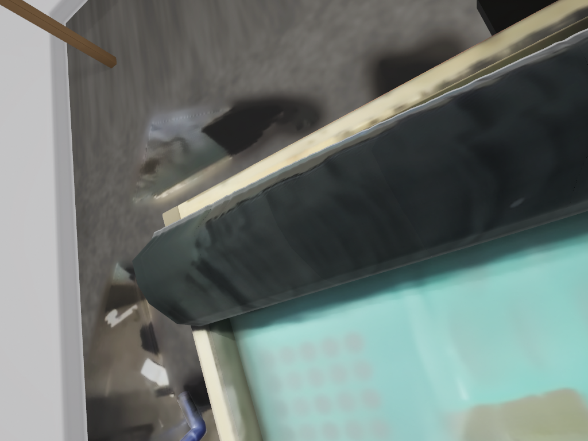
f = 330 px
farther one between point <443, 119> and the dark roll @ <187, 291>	The dark roll @ <187, 291>.
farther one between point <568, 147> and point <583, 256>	Point <583, 256>.
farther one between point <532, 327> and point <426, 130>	Point <532, 327>.
